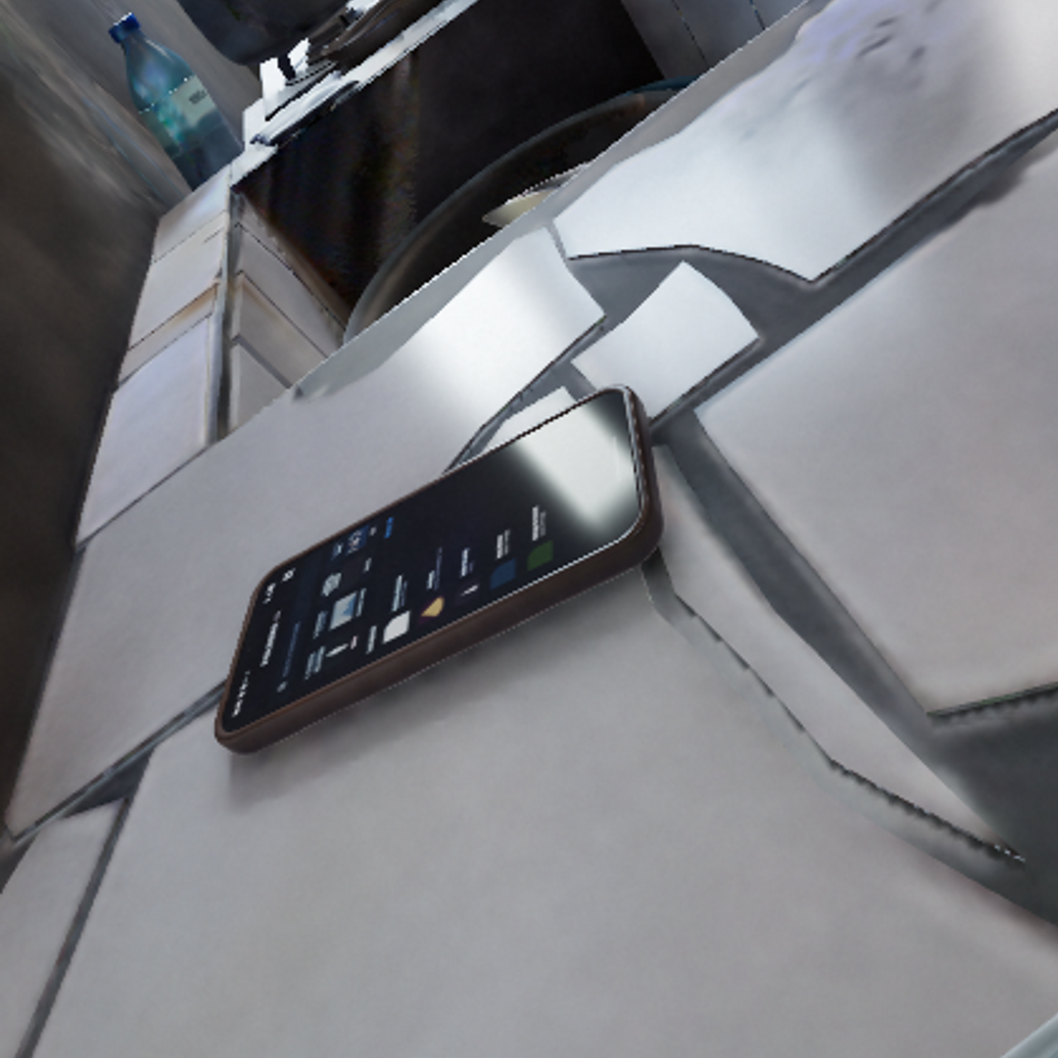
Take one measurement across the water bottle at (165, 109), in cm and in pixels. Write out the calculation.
Real span ≈ 7.6 cm
Edges: (145, 123), (201, 85)
Span in pixels = √((201 − 145)² + (123 − 85)²) = 68 px
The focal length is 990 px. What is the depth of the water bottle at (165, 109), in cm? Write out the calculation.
Depth = focal length × real span / span in pixels = 990 × 7.6 / 68 = 110.6 cm
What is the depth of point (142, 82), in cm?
109.5
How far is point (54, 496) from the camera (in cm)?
56.7
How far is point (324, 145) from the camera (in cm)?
102.6
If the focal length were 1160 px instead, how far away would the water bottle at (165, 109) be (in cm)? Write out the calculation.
Depth = focal length × real span / span in pixels = 1160 × 7.6 / 68 = 129.6 cm
